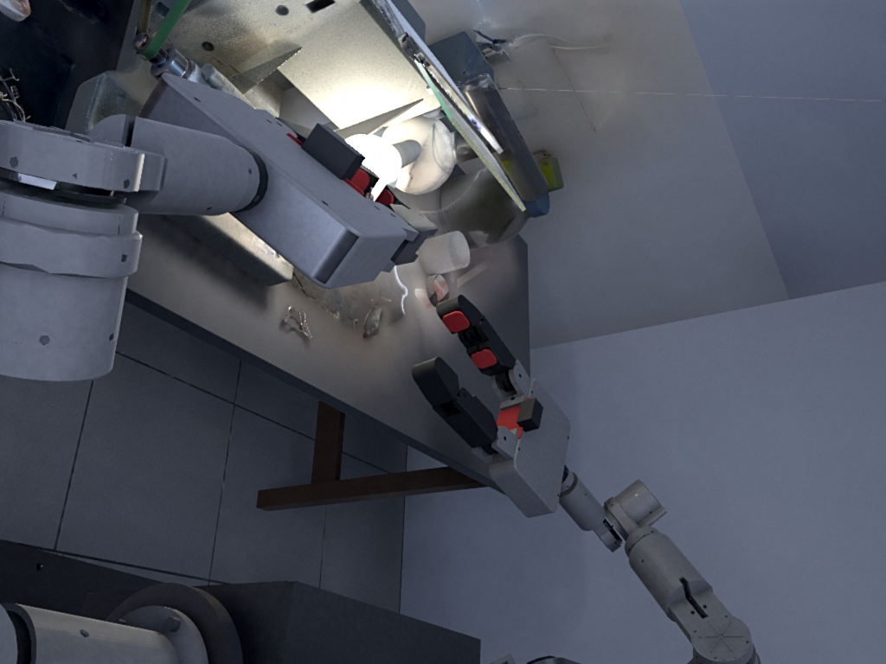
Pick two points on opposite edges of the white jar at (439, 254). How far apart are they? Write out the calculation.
Physical size ≈ 9.4 cm
Edge pixels: (420, 259), (468, 247)
Size in the image = √((468 - 420)² + (259 - 247)²) = 49 px
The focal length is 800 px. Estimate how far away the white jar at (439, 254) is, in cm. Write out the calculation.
Distance from the camera = focal length × physical size / size in the image = 800 × 9.4 / 49 = 153.5 cm
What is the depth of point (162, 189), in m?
0.39
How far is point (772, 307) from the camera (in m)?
2.23
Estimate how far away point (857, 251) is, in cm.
197.1
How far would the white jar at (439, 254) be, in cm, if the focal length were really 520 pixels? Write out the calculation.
Distance from the camera = focal length × physical size / size in the image = 520 × 9.4 / 49 = 99.8 cm
